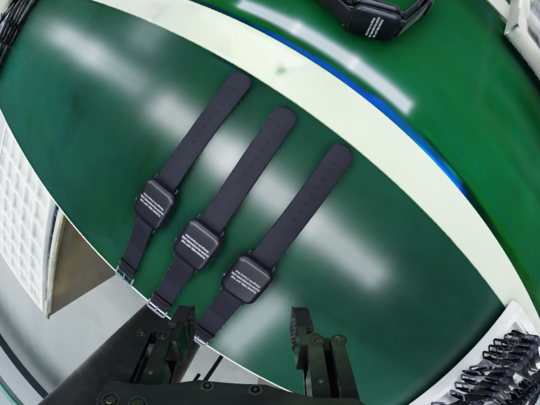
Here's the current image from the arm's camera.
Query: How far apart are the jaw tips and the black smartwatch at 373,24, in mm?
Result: 232 mm.
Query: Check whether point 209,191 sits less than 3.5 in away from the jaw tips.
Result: No.
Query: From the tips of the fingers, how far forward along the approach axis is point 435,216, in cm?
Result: 6.7 cm.
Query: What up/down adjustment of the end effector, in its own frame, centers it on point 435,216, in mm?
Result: 37 mm up.
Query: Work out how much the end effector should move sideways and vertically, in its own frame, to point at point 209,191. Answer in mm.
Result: 36 mm left, then 53 mm up.
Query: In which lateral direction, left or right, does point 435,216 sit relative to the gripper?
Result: Right.
